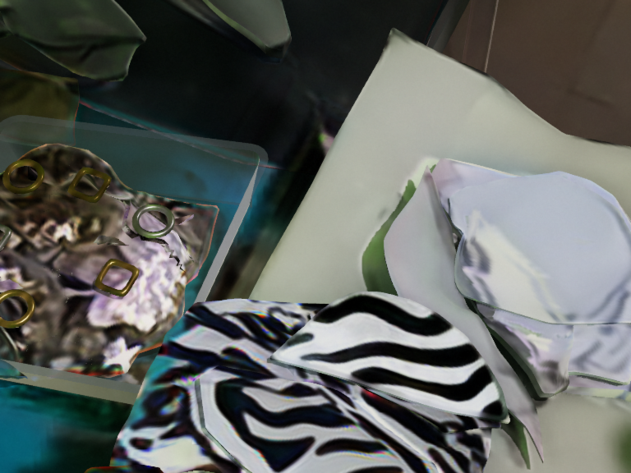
In the real scene, pixel (105, 192) and the zebra print cloth near (450, 365) are separated by 286 millimeters, point to point.
Depth comparison of pixel (5, 262) and the zebra print cloth near (450, 365): the farther is pixel (5, 262).
As the crow flies, pixel (511, 384) to pixel (209, 226) is 267 millimeters.
